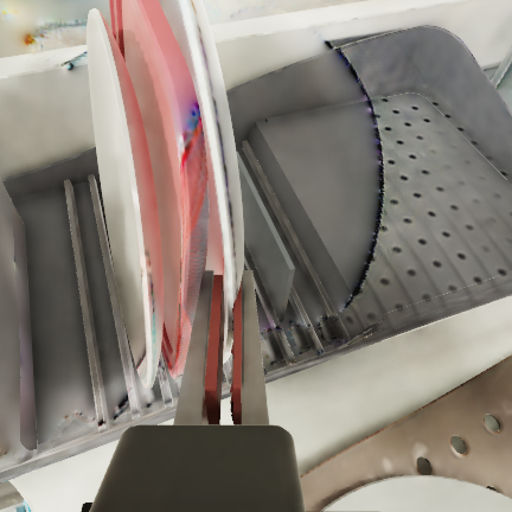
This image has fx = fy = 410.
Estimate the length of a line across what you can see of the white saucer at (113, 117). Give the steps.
True size: about 13.1 cm
Edge pixels: (103, 17), (155, 378)
Size in the image = sqrt((155 - 103)^2 + (378 - 17)^2) = 365 px
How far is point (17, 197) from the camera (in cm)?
32.7
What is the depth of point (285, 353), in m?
0.250
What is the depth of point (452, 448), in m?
0.234
